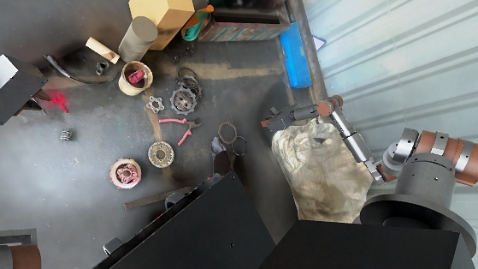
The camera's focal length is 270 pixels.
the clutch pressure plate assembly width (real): 105 millimeters
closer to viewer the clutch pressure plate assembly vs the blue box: the clutch pressure plate assembly
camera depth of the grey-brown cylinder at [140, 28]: 919 millimeters
